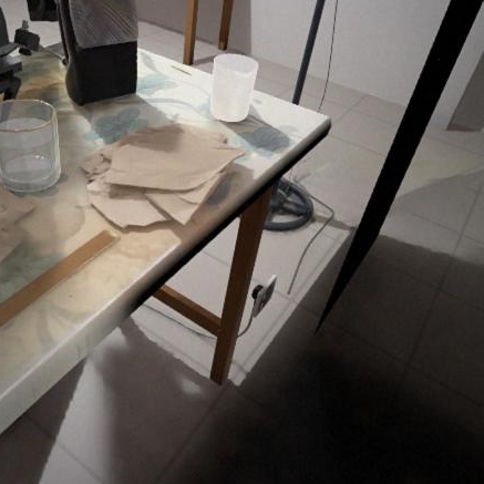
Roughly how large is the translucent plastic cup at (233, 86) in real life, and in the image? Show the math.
Actual size ≈ 11.9 cm
Opposite edges: (230, 121), (236, 54)
Size in the image = √((236 − 230)² + (121 − 54)²) = 67 px
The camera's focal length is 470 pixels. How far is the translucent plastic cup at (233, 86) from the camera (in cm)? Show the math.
Distance from the camera = focal length × actual size / size in the image = 470 × 11.9 / 67 = 83.5 cm
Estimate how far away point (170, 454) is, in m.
1.162
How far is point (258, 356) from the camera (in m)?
1.407
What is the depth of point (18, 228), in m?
0.562
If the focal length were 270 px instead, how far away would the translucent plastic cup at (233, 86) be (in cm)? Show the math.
Distance from the camera = focal length × actual size / size in the image = 270 × 11.9 / 67 = 48.0 cm
